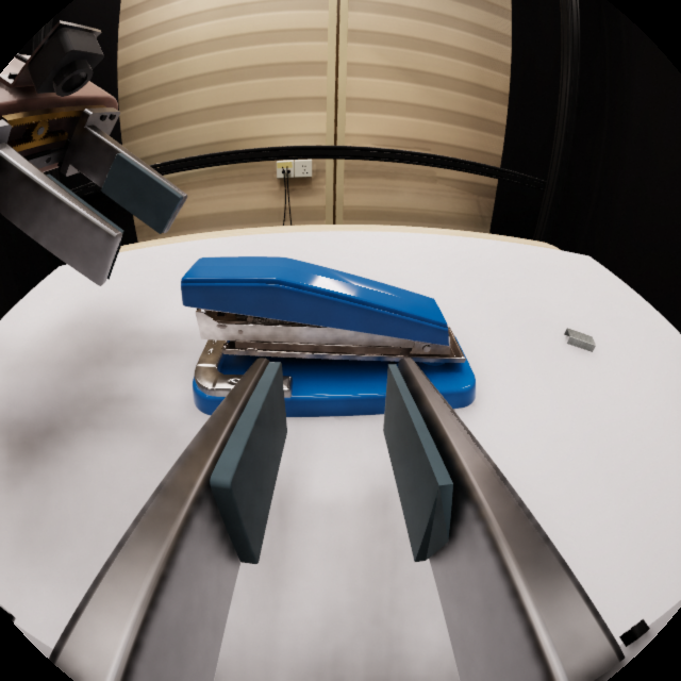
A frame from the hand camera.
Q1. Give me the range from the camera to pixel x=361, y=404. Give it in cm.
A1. 12.2 centimetres

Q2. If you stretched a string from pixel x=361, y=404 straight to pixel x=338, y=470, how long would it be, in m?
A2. 0.030 metres

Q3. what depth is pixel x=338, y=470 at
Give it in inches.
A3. 4.1 inches

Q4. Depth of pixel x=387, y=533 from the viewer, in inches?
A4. 3.3 inches

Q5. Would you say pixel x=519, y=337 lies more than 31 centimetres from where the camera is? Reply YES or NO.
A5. NO

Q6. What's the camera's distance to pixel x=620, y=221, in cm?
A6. 73.9 centimetres

